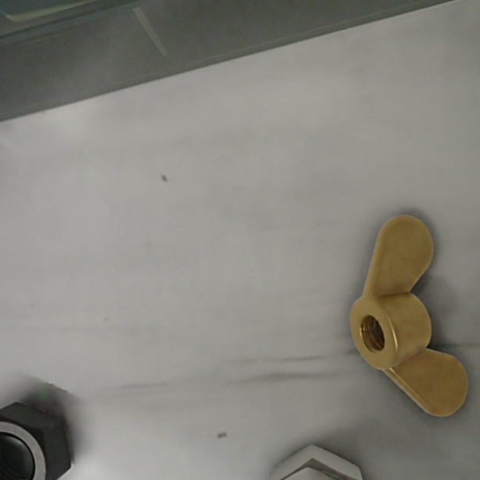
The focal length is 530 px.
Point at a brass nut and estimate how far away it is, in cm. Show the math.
Pixel: (395, 338)
Endpoints: (378, 233), (423, 409)
Apparent size = √((423 − 378)² + (409 − 233)²) = 182 px
True size ≈ 4.3 cm
Depth = focal length × true size ÷ apparent size = 530 × 4.3 ÷ 182 = 12.5 cm
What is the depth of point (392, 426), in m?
0.137
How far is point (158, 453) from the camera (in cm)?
14.1
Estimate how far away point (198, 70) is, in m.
0.135
